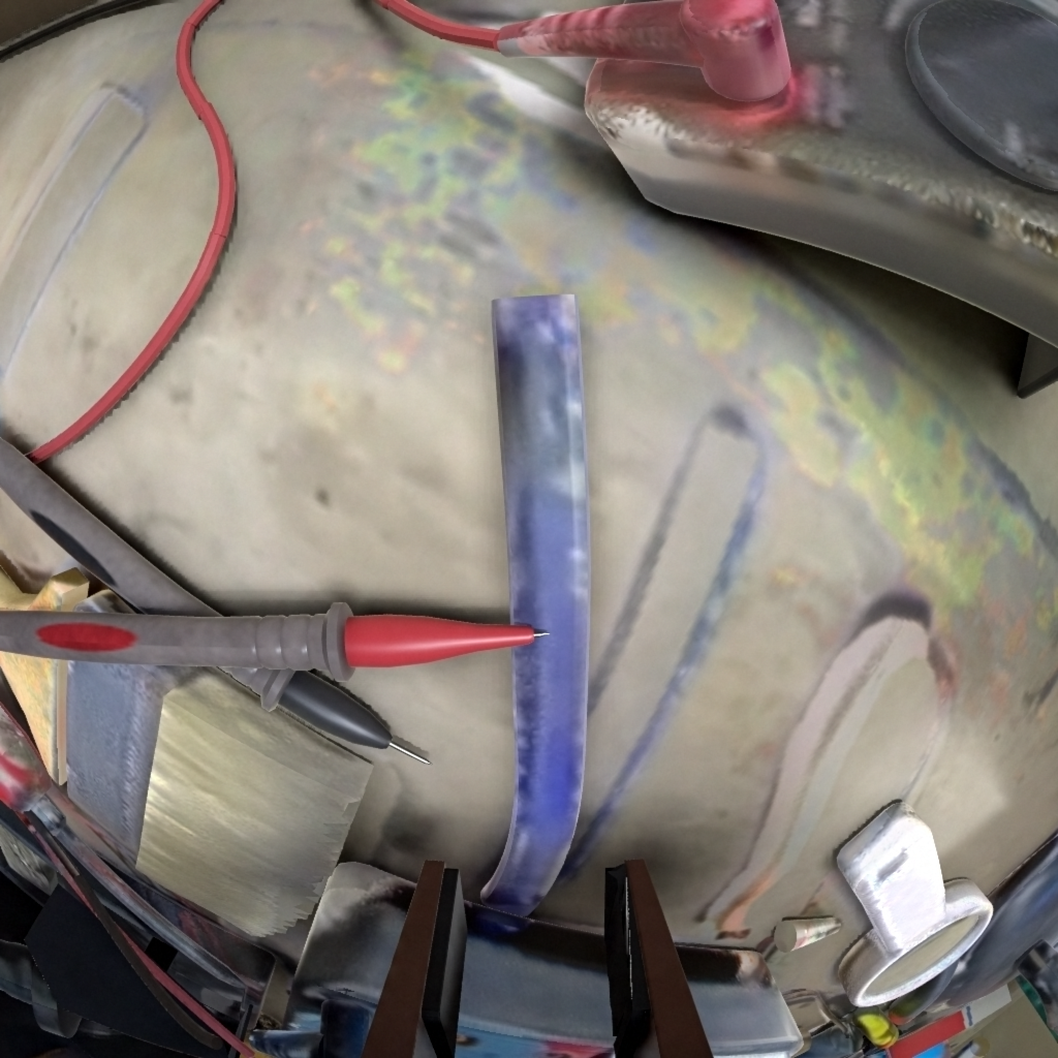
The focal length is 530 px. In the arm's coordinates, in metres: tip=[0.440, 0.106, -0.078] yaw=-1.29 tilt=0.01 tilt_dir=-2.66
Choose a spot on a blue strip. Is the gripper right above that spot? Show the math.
Blue strip: pixel (554, 770)
Spot straight below the gripper: (533, 859)
Offset right in the picture ~ 0.004 m
Offset up in the picture ~ 0.029 m
Picture right, in the arm's axes = (cos(yaw), sin(yaw)) = (cos(-1.29), sin(-1.29)) = (0.277, -0.961)
Picture up, in the arm's axes = (-sin(yaw), cos(yaw)) = (0.961, 0.277)
Move = offset right * picture right + offset up * picture up = 0.004 * (0.277, -0.961) + 0.029 * (0.961, 0.277) = (0.029, 0.004) m
Goal = tip + move = (0.440, 0.106) + (0.029, 0.004) = (0.469, 0.110) m
Distance to move = sqrt(0.029**2 + 0.004**2) = 0.029 m
Lined up (within 0.02 m)? 0.029 >= 0.02, so no
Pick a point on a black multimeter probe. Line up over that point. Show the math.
Black multimeter probe: pixel (19, 487)
Spot straight below the gripper: (533, 859)
Offset right in the picture ~ -0.115 m
Offset up in the picture ~ 0.091 m
Picture right, in the arm's axes = (cos(yaw), sin(yaw)) = (cos(-1.29), sin(-1.29)) = (0.277, -0.961)
Picture up, in the arm's axes = (-sin(yaw), cos(yaw)) = (0.961, 0.277)
Move = offset right * picture right + offset up * picture up = -0.115 * (0.277, -0.961) + 0.091 * (0.961, 0.277) = (0.056, 0.136) m
Goal = tip + move = (0.440, 0.106) + (0.056, 0.136) = (0.496, 0.242) m
Distance to move = sqrt(0.056**2 + 0.136**2) = 0.147 m
Lined up before moving (within 0.02 m)? 0.147 >= 0.02, so no
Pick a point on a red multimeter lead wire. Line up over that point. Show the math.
Red multimeter lead wire: pixel (224, 192)
Spot straight below the gripper: (533, 859)
Offset right in the picture ~ -0.060 m
Offset up in the picture ~ 0.148 m
Picture right, in the arm's axes = (cos(yaw), sin(yaw)) = (cos(-1.29), sin(-1.29)) = (0.277, -0.961)
Picture up, in the arm's axes = (-sin(yaw), cos(yaw)) = (0.961, 0.277)
Move = offset right * picture right + offset up * picture up = -0.060 * (0.277, -0.961) + 0.148 * (0.961, 0.277) = (0.126, 0.099) m
Goal = tip + move = (0.440, 0.106) + (0.126, 0.099) = (0.566, 0.205) m
Distance to move = sqrt(0.126**2 + 0.099**2) = 0.160 m
Lined up before moving (within 0.02 m)? 0.160 >= 0.02, so no
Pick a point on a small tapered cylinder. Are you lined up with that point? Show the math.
Small tapered cylinder: pixel (792, 931)
Spot straight below the gripper: (533, 859)
Offset right in the picture ~ 0.085 m
Offset up in the picture ~ -0.055 m
Picture right, in the arm's axes = (cos(yaw), sin(yaw)) = (cos(-1.29), sin(-1.29)) = (0.277, -0.961)
Picture up, in the arm's axes = (-sin(yaw), cos(yaw)) = (0.961, 0.277)
Move = offset right * picture right + offset up * picture up = 0.085 * (0.277, -0.961) + (-0.055) * (0.961, 0.277) = (-0.029, -0.097) m
Goal = tip + move = (0.440, 0.106) + (-0.029, -0.097) = (0.411, 0.009) m
Distance to move = sqrt((-0.029)**2 + (-0.097)**2) = 0.101 m
Lined up (within 0.02 m)? 0.101 >= 0.02, so no
